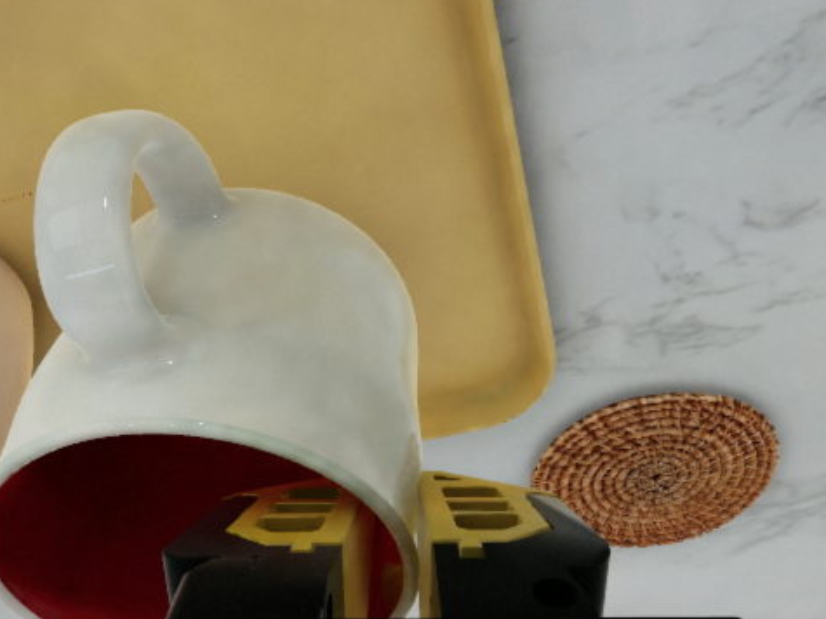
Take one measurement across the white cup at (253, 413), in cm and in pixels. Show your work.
Real span ≈ 7.4 cm
Edge pixels: (38, 367), (422, 450)
Span in pixels = √((422 − 38)² + (450 − 367)²) = 393 px
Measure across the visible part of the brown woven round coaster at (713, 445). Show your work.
Real span ≈ 10.8 cm
Edge pixels: (533, 470), (773, 470)
Span in pixels = 773 − 533 = 240 px
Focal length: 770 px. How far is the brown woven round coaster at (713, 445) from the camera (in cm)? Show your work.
Depth = focal length × real span / span in pixels = 770 × 10.8 / 240 = 34.6 cm
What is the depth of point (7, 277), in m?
0.250
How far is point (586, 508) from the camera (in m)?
0.359
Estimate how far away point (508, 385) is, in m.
0.299
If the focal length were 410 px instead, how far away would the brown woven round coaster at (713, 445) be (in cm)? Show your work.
Depth = focal length × real span / span in pixels = 410 × 10.8 / 240 = 18.4 cm
